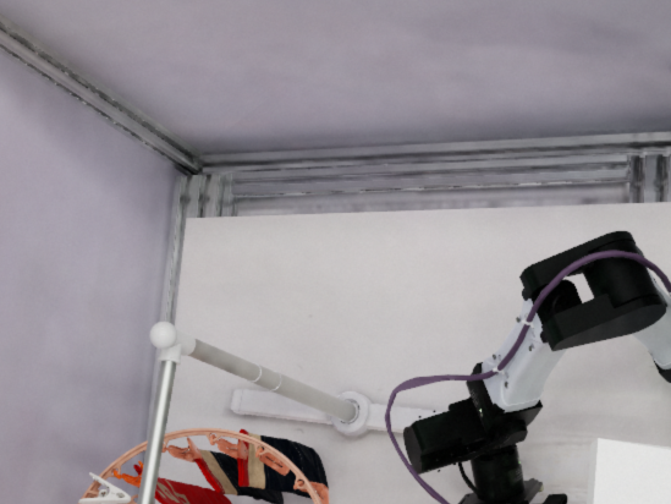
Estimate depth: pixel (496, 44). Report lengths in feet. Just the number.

8.0

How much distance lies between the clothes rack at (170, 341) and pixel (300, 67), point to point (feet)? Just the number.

1.7

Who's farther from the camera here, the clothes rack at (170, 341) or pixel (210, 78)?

pixel (210, 78)

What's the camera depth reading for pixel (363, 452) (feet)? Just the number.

8.7

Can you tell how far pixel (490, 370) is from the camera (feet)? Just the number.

7.5

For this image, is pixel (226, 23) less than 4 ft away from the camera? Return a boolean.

false

